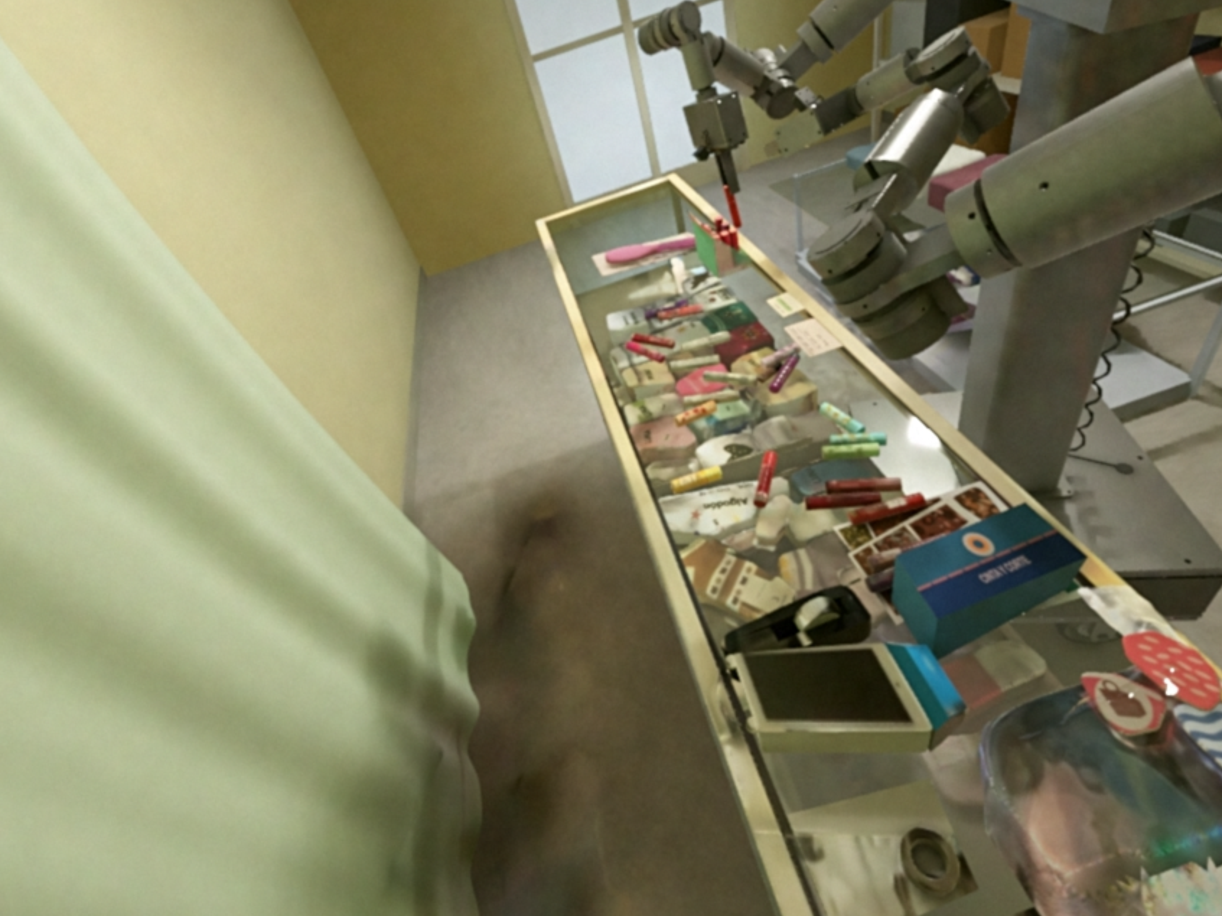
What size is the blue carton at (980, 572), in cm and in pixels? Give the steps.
Physical size ≈ 16.3 cm
Endpoints: (901, 616), (1057, 530)
Size in pixels = √((1057 − 901)² + (616 − 530)²) = 178 px
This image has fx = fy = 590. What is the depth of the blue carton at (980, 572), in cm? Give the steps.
Distance from the camera = focal length × physical size / size in pixels = 590 × 16.3 / 178 = 54.0 cm
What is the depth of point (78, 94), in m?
1.201
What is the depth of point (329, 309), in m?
2.116
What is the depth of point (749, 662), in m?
0.553
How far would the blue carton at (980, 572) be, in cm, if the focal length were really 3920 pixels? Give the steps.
Distance from the camera = focal length × physical size / size in pixels = 3920 × 16.3 / 178 = 359.0 cm
